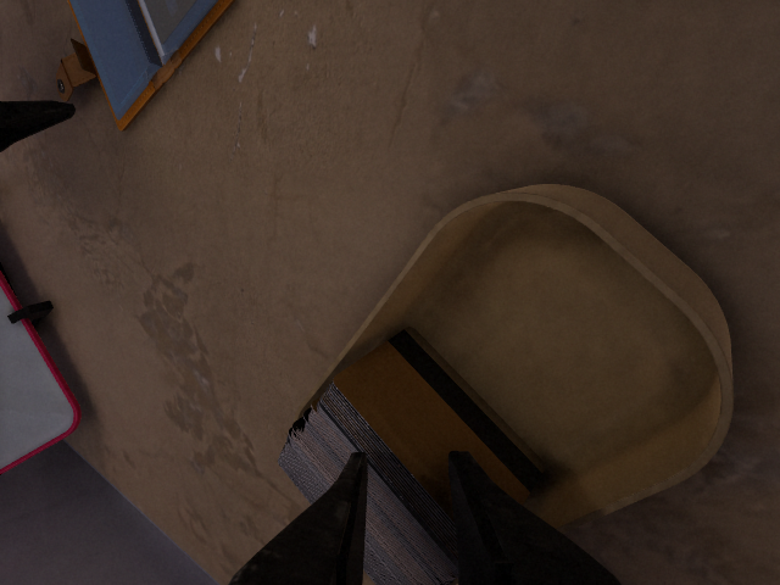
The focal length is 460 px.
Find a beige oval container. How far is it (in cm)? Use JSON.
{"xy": [567, 346], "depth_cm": 17.7}
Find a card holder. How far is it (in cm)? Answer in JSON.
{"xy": [110, 54], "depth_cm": 28.8}
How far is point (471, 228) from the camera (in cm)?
17.4
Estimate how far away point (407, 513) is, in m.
0.17
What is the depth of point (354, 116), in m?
0.21
